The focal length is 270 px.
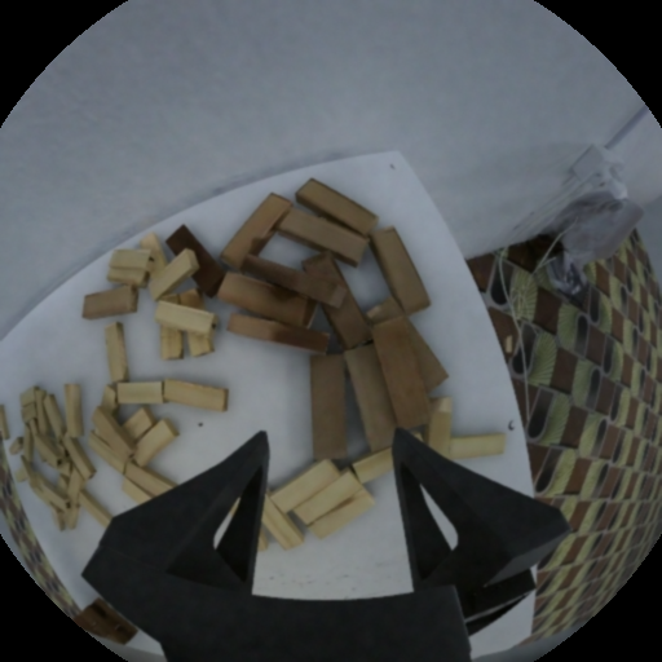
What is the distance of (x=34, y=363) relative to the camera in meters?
0.177

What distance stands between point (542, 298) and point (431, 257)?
0.894 m

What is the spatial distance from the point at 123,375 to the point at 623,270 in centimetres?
195.7

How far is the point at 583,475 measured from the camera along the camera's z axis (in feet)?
2.086

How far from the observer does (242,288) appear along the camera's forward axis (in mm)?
181

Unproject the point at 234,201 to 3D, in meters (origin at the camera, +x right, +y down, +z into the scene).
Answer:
(-0.086, -0.116, 0.209)

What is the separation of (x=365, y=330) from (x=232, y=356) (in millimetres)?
97

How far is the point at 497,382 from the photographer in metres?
0.184

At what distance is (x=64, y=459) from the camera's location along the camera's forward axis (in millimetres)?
152

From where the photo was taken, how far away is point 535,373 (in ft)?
2.341

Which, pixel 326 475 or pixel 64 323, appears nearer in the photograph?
pixel 326 475

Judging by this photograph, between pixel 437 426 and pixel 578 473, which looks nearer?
pixel 437 426

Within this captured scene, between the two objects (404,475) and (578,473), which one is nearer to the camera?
(404,475)

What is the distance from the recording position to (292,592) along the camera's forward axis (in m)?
0.149

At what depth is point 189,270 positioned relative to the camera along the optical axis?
0.575 ft

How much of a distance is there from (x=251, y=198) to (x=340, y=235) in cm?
9.3

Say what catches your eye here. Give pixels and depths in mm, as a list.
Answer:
- brown block (321,395): 170 mm
- light block (186,265): 172 mm

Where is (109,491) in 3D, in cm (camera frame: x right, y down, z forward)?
(-21.1, 15.4, 15.9)
